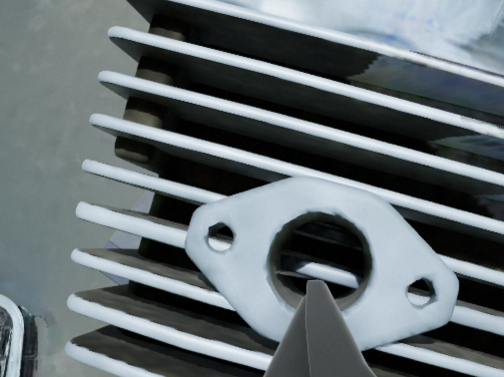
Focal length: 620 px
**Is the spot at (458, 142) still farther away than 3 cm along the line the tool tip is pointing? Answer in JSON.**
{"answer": true}

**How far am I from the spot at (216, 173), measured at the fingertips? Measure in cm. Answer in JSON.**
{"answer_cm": 6.3}

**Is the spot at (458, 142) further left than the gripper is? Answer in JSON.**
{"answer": false}

